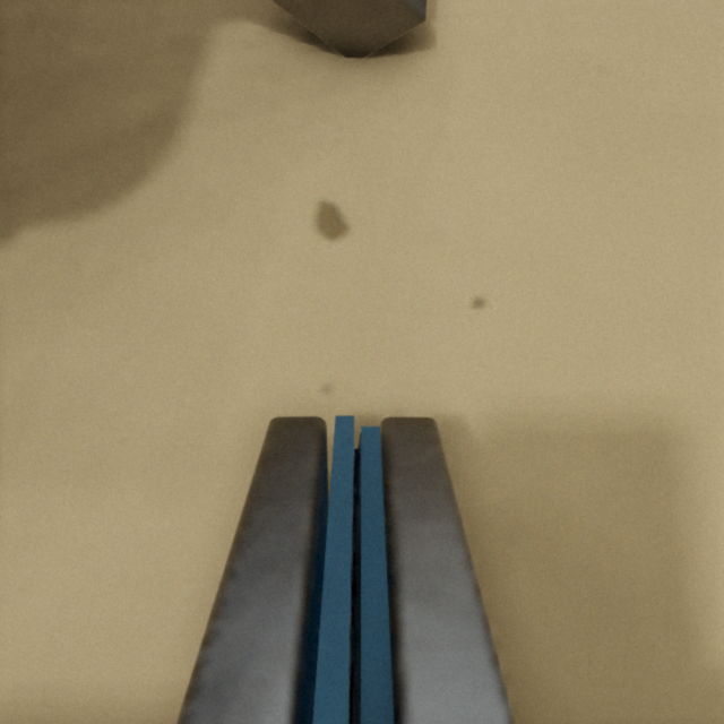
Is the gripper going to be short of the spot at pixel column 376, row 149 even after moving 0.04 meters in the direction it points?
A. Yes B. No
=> A.
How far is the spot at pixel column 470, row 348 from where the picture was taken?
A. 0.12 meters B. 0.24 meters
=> A.
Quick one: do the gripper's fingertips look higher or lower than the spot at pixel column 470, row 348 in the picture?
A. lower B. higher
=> A.
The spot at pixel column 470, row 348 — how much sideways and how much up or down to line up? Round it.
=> right by 0.02 meters and up by 0.00 meters
